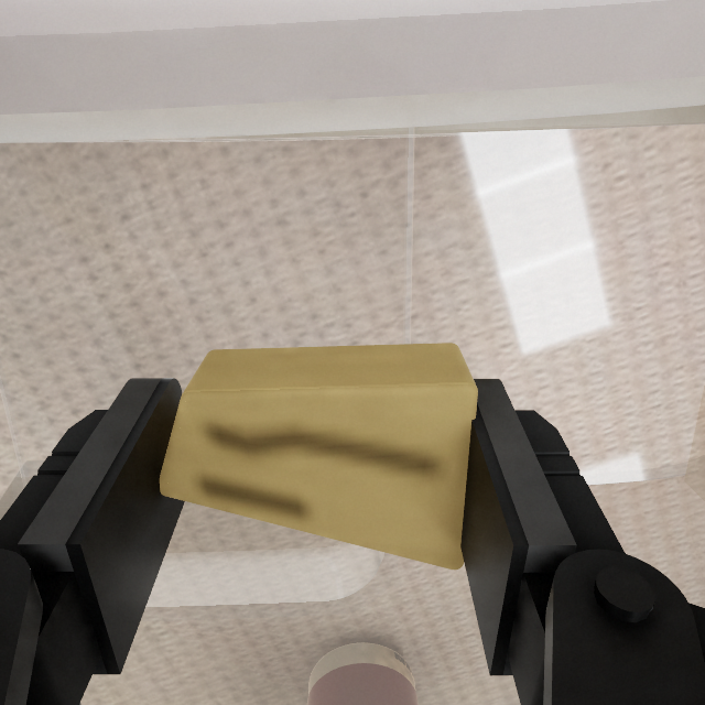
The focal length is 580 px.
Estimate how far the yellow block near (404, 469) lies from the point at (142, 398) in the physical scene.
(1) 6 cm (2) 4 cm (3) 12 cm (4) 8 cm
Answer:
(2)
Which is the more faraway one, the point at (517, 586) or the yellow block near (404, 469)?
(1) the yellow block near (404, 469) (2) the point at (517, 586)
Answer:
(1)
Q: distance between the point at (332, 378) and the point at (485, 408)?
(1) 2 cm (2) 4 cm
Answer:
(1)
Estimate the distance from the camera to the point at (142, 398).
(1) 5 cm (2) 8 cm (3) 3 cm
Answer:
(2)
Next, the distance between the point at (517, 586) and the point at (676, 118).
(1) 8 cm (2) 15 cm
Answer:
(1)
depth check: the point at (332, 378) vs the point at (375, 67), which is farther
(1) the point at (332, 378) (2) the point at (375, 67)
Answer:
(1)
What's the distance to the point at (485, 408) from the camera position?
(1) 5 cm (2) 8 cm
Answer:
(2)
